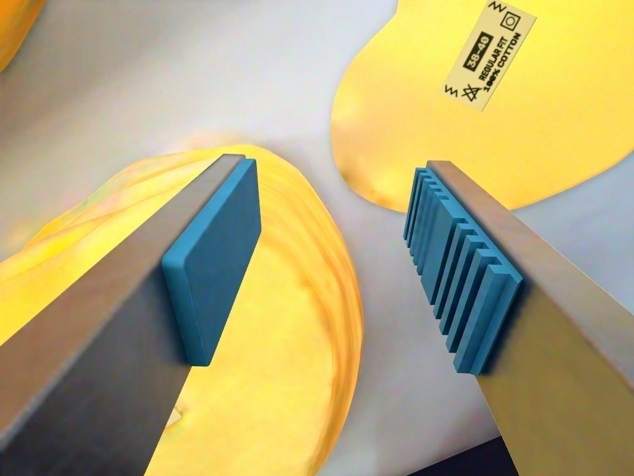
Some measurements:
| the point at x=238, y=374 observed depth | 12.6 centimeters |
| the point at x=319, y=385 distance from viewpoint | 12.9 centimeters |
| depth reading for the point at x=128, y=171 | 16.6 centimeters |
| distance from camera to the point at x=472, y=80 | 16.8 centimeters |
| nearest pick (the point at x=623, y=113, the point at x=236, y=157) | The point at x=236, y=157 |
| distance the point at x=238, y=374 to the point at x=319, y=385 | 3.3 centimeters |
